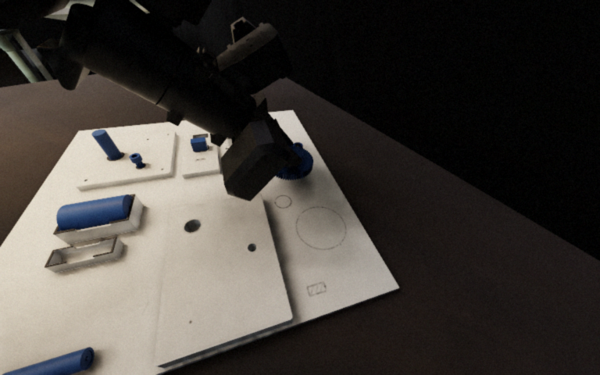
[request] Is the small blue cylinder at pixel (102,137) less than 20 cm away from where the picture was taken? Format: JSON
[reply] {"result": false}
[request] Is the large blue cylinder at pixel (114,208) less than 40 cm away from where the picture was taken? Format: JSON
[reply] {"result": true}
[request] Is the spot at (451,234) less than 10 cm away from where the picture was taken? Format: JSON
[reply] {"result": false}
[request] Is the spot at (122,160) less than 50 cm away from where the picture was taken? Format: JSON
[reply] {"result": true}
[request] Is the spot at (473,291) less than 11 cm away from where the picture was taken? Format: JSON
[reply] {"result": false}
[request] Is the spot at (183,326) less than 10 cm away from where the picture was taken? Format: JSON
[reply] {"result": false}
[request] Give the 3D distance separating the large blue cylinder at pixel (114,208) and the small blue cylinder at pixel (102,137). Give it in cm. Format: JSON
[reply] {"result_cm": 12.6}
[request] Does the spot at (86,1) or the spot at (158,337) sit farther from the camera? Format: JSON
[reply] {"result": "spot at (86,1)"}
